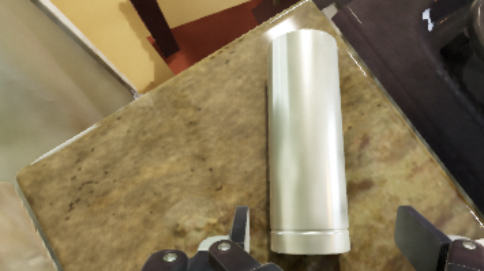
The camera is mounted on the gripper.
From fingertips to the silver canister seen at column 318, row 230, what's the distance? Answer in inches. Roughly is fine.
1 in
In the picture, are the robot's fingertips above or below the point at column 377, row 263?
above
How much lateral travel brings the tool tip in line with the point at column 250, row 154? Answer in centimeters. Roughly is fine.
4 cm to the left
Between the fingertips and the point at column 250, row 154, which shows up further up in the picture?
the point at column 250, row 154
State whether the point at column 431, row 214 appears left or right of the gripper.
right
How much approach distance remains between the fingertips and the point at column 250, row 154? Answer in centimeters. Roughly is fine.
9 cm
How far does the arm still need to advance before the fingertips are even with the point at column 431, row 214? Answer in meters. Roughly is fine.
0.07 m
